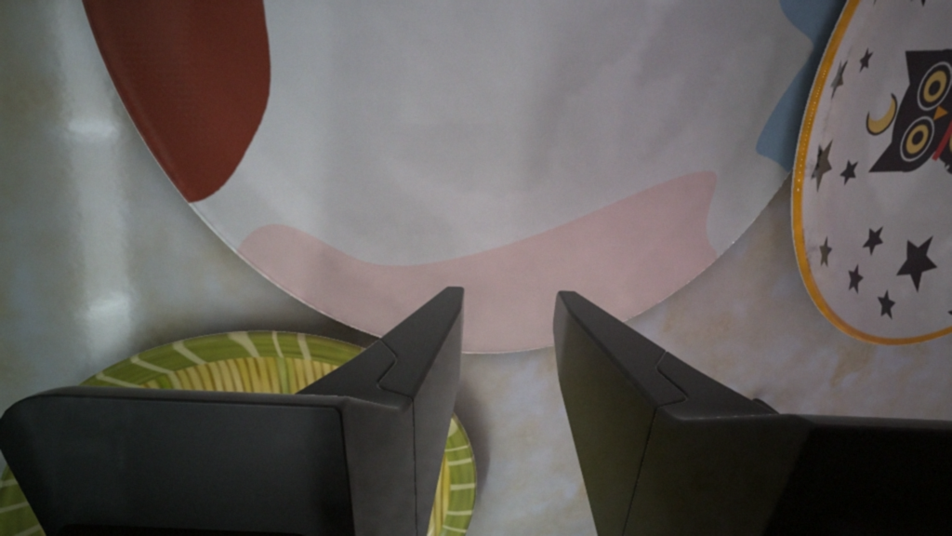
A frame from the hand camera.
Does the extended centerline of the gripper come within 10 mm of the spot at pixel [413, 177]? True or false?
false
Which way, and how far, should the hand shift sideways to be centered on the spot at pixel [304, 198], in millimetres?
That's 66 mm left.
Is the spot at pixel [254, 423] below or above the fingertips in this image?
In the image, the spot at pixel [254, 423] is below the fingertips.
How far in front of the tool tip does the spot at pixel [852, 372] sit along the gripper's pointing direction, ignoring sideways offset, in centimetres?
Approximately 12.7 cm.
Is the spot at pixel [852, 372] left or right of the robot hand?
For the spot at pixel [852, 372], it's right.
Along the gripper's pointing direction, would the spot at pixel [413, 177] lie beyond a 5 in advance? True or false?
false
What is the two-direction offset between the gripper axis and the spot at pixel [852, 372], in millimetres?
Move the gripper 210 mm right and 114 mm down.
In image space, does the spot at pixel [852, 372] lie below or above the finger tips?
The spot at pixel [852, 372] appears below the finger tips in the image.
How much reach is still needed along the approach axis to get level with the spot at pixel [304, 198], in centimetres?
Roughly 5.2 cm.
